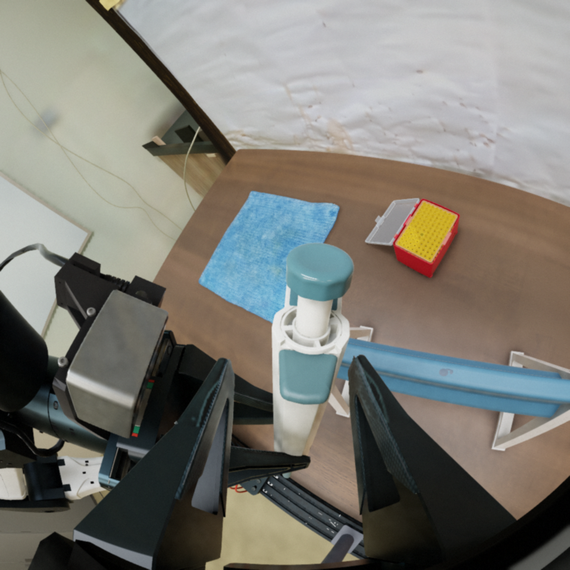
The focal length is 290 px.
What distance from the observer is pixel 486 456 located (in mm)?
331

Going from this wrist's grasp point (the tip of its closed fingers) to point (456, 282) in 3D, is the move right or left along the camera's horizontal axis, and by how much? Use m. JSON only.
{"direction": "right", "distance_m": 0.313}

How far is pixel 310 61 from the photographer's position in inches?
18.94

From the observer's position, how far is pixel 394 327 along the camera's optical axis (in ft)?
1.620

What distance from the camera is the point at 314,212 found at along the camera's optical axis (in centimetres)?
67.3

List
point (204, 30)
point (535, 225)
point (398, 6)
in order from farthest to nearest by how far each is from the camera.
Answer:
point (204, 30) → point (535, 225) → point (398, 6)

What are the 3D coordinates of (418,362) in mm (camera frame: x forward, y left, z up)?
(215, -111, -64)

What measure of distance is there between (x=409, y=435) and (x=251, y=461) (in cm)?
8.8

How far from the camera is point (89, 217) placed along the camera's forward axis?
129.7cm

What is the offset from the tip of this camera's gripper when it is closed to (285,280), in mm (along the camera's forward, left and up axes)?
(528, 3, 41)

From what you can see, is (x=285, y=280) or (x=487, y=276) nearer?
(x=487, y=276)

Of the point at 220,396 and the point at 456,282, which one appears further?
the point at 456,282

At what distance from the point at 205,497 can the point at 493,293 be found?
0.538 meters

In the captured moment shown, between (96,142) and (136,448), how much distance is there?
164.1cm

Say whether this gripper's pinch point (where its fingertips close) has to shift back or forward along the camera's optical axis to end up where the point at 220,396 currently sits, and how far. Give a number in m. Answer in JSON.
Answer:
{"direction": "back", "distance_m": 0.021}

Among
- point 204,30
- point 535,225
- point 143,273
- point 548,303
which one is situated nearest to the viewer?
point 548,303

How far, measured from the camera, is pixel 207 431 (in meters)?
0.072

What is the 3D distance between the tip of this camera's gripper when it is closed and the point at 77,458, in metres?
0.416

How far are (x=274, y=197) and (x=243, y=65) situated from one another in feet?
1.201

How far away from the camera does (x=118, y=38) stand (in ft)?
3.179

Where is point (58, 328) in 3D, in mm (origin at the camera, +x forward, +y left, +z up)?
(1305, 1319, -251)

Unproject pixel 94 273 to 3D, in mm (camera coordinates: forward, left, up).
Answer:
(107, 83, 5)

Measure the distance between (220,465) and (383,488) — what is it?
0.059 meters

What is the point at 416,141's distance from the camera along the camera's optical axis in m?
0.552

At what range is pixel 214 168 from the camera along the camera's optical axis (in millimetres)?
1270

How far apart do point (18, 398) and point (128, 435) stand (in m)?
0.084

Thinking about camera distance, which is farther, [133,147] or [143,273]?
[143,273]
